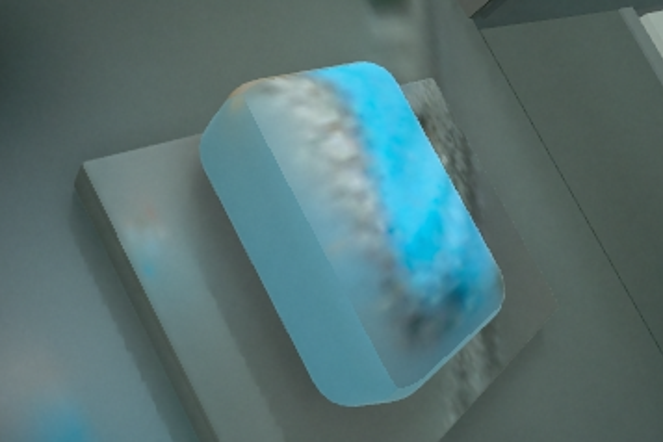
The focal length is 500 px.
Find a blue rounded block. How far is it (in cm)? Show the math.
Location: (350, 175)
Opposite edges: (273, 76), (432, 374)
Size in the image = √((432 - 273)² + (374 - 76)²) = 338 px
True size ≈ 8.3 cm
Depth = focal length · true size / size in the image = 500 · 8.3 / 338 = 12.3 cm
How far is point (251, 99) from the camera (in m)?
0.121
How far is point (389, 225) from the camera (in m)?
0.128
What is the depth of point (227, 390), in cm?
12.7
